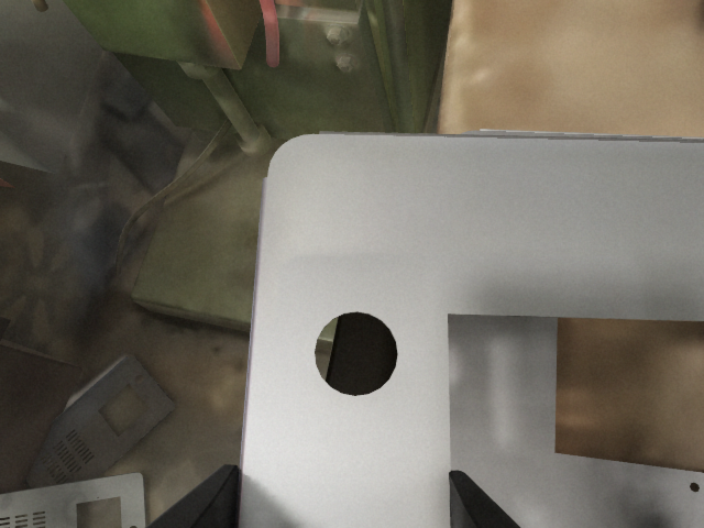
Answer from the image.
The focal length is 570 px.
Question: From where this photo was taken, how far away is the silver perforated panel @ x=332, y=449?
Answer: 4.1 in

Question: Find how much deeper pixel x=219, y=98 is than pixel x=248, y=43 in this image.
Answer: 5.8 in

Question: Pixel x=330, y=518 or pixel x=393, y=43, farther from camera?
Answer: Pixel x=393, y=43

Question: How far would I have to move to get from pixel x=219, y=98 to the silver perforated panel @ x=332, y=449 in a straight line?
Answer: 28.3 in

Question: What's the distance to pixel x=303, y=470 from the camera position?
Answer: 4.1 in

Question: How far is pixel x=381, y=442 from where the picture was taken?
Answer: 4.2 in

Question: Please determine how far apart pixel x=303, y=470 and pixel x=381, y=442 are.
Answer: 0.6 in

